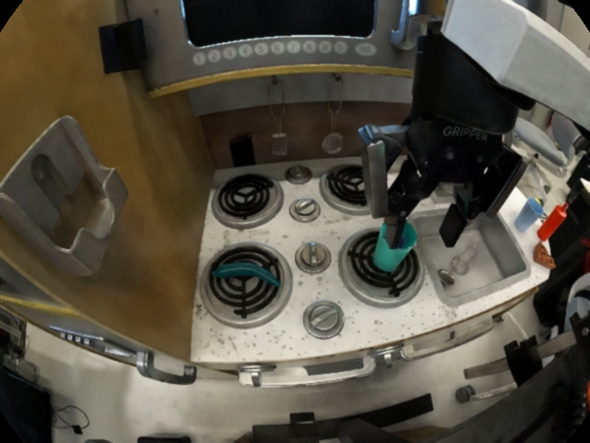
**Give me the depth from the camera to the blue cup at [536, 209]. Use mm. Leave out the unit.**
329

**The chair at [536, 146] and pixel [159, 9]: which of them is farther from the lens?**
chair at [536, 146]

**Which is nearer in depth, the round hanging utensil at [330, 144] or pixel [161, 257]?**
pixel [161, 257]

